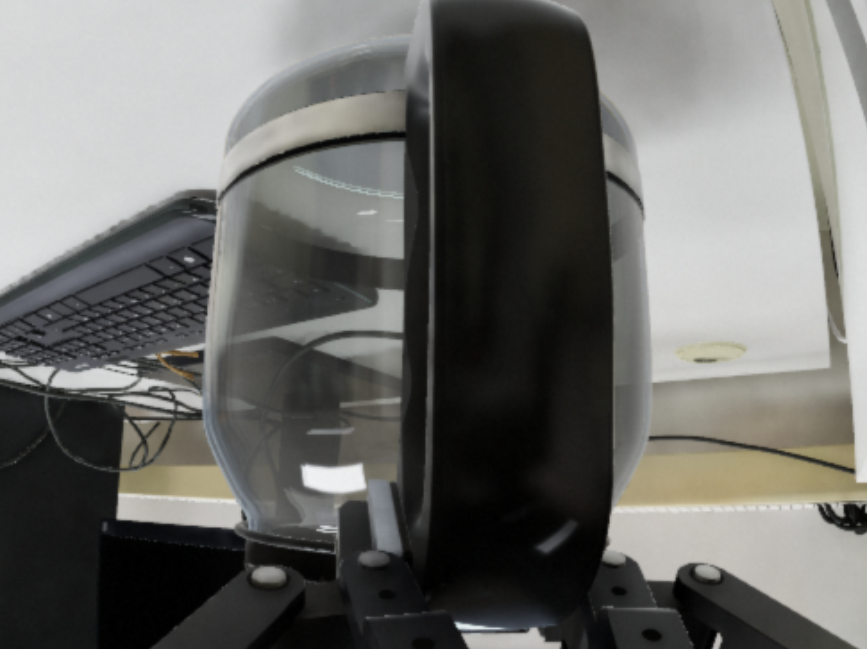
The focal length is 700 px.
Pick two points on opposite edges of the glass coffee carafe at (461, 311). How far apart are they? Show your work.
Actual span ≈ 12.7 cm
Endpoints: (207, 311), (648, 311)
Apparent span = 648 − 207 = 441 px
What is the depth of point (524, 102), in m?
0.111
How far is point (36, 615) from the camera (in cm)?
96.6
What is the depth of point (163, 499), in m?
1.333
